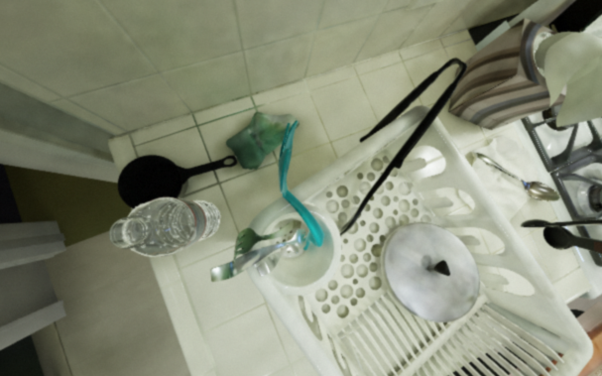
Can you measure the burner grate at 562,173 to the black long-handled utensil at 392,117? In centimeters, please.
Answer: distance from the burner grate at 562,173 to the black long-handled utensil at 392,117 is roughly 49.1 cm
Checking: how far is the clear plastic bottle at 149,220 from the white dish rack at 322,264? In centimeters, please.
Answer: The Euclidean distance from the clear plastic bottle at 149,220 to the white dish rack at 322,264 measures 21.0 cm.
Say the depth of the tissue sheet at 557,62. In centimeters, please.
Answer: The camera sees the tissue sheet at 557,62 at a depth of 29.0 cm.
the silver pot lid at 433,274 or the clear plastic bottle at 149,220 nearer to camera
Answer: From the camera's viewpoint, the closer of the silver pot lid at 433,274 and the clear plastic bottle at 149,220 is the clear plastic bottle.
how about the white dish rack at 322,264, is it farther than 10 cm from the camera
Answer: Yes
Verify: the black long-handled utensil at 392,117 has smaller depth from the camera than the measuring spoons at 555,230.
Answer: Yes
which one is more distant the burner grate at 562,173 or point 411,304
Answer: For the burner grate at 562,173 versus point 411,304, the deeper object is the burner grate at 562,173.
